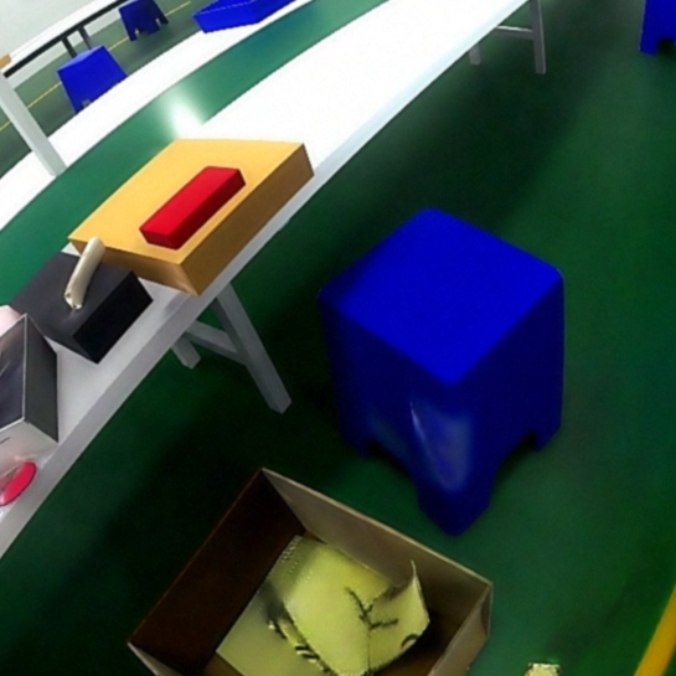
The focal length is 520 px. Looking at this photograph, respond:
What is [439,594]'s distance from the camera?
765 millimetres

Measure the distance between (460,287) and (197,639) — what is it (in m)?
0.768

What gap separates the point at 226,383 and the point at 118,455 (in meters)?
0.350

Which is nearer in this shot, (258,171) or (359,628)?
(258,171)

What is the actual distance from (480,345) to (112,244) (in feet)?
1.613

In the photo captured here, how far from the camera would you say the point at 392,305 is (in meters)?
0.792

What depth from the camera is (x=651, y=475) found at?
960 mm

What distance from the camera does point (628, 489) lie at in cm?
95.4

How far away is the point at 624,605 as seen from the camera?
80.7 cm

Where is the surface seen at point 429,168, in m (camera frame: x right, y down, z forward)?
(0.336, -0.610, 1.807)

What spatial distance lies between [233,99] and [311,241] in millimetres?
771

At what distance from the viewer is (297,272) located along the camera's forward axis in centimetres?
158.1

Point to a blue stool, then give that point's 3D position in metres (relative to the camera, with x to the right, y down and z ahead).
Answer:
(459, 369), at (0.163, 0.038, 0.694)

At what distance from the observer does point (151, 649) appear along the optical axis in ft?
2.317

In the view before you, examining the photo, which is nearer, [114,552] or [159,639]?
[159,639]

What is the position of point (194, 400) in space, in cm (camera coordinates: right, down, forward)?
(-38.0, 16.0, 134.4)

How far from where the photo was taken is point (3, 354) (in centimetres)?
48.1

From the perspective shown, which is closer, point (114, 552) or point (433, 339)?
point (433, 339)
